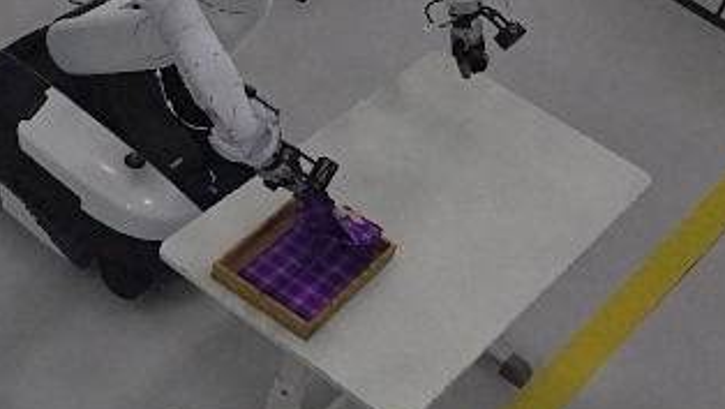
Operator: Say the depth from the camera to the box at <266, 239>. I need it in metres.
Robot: 2.88
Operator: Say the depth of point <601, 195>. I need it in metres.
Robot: 3.20
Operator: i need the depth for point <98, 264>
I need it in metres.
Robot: 3.47
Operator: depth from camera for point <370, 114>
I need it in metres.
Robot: 3.24
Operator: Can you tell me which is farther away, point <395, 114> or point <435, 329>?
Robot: point <395, 114>
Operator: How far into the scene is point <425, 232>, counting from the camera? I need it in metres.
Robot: 3.00
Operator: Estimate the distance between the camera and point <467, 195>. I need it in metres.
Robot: 3.11
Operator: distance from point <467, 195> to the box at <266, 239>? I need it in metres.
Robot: 0.48
